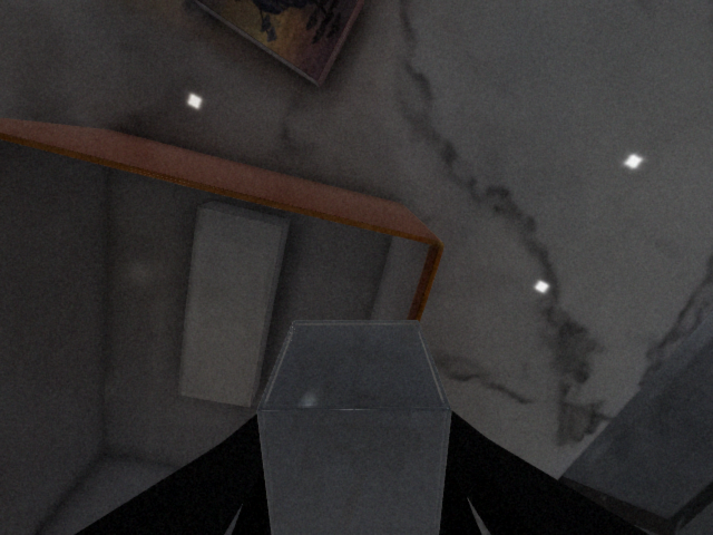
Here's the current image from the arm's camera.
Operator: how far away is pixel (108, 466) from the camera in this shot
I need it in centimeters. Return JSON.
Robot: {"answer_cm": 29.4}
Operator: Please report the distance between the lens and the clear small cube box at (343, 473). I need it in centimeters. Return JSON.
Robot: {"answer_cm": 7.9}
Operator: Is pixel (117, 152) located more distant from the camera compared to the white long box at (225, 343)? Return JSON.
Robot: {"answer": false}
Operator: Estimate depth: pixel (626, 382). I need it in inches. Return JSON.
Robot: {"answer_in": 11.5}
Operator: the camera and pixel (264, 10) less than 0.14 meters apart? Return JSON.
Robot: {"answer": false}
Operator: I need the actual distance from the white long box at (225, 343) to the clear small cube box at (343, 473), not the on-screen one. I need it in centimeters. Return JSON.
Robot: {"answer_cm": 18.6}
